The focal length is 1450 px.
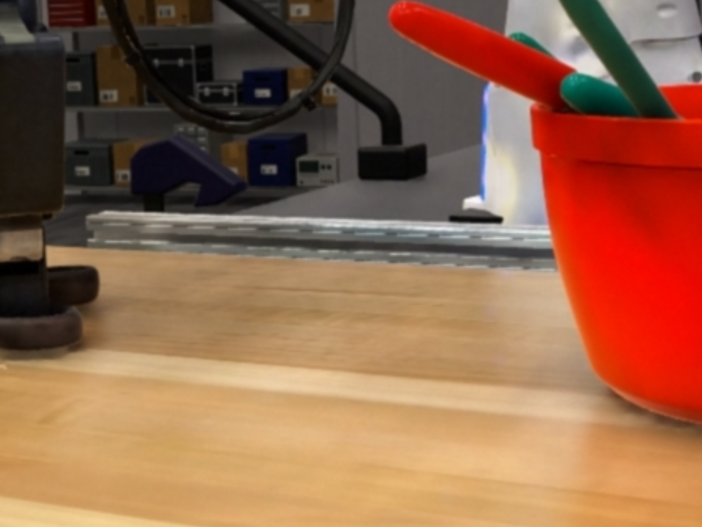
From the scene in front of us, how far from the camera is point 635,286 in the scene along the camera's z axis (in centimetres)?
36.2

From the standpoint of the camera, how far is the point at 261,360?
0.464 metres

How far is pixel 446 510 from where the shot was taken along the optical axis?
321 millimetres

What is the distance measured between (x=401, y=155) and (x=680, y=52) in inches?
18.40

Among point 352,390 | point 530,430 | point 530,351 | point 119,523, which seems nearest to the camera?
point 119,523

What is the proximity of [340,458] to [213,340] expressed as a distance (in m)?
0.143

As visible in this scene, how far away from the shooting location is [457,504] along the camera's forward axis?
1.066ft

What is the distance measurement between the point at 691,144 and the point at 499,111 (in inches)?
21.92

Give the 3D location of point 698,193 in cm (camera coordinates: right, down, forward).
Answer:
(8.2, -1.7, 34.2)

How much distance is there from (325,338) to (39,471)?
0.151m

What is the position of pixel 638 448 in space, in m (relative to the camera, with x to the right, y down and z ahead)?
(0.071, 0.046, 0.360)

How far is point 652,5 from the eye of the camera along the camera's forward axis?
829 millimetres

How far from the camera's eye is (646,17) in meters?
0.828

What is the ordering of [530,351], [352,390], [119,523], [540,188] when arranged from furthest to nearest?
[540,188]
[530,351]
[352,390]
[119,523]

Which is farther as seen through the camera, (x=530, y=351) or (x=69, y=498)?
(x=530, y=351)

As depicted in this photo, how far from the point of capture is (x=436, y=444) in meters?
0.369

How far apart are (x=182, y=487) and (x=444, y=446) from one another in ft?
0.224

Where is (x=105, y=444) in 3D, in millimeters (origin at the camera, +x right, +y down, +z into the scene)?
(-64, 48, 379)

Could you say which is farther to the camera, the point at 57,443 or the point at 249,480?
the point at 57,443

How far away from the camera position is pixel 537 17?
0.844 meters

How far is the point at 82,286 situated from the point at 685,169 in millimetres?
275

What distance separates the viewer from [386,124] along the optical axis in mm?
1303

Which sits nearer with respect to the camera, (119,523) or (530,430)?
(119,523)
